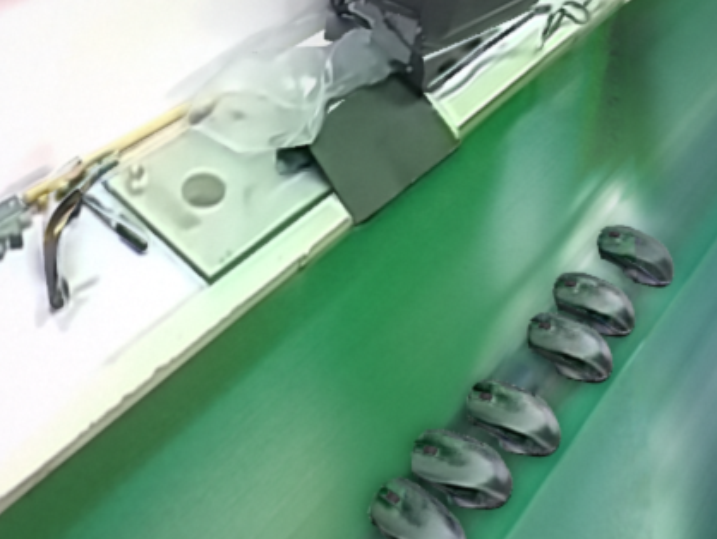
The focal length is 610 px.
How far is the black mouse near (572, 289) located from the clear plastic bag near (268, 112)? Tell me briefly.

About 47.8 cm.

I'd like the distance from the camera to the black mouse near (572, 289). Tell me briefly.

It's 80.4 cm away.

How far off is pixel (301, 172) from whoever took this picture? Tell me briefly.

That's 85.8 cm.

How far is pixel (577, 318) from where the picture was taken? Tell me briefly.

I'd say 81.2 cm.

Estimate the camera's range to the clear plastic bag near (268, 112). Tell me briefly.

86.2 cm or so.

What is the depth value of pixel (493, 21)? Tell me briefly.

It's 108.2 cm away.

